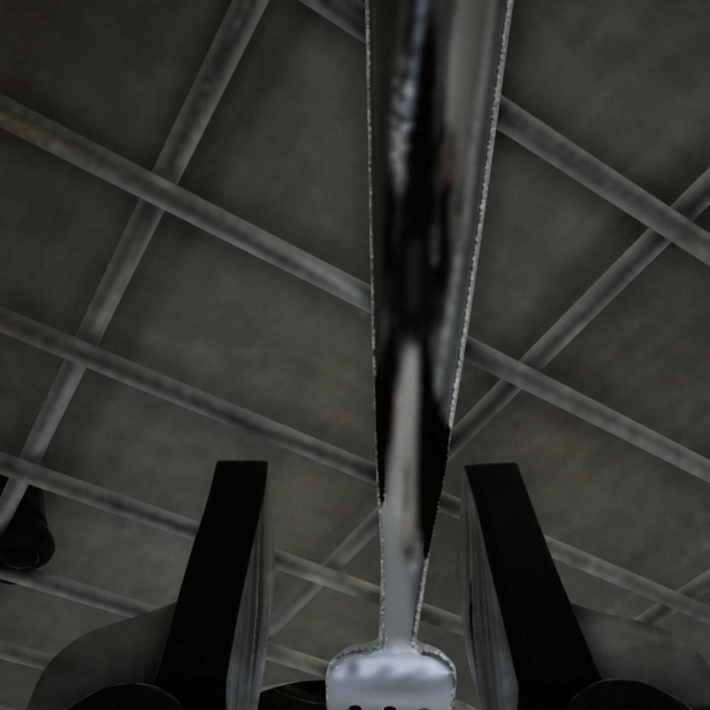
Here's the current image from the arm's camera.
the metal sink grid located at <18, 493> depth ... 0.115m.
distance between the metal sink grid located at <18, 493> and the fork located at <419, 182> ... 0.084m.
the spot at pixel <317, 700> distance from lens ... 0.296m.
farther target (the spot at pixel <483, 432>, the fork located at <419, 182>) ... The spot at pixel <483, 432>.
the spot at pixel <694, 380> vs the spot at pixel <339, 483> nearer camera ... The spot at pixel <694, 380>.
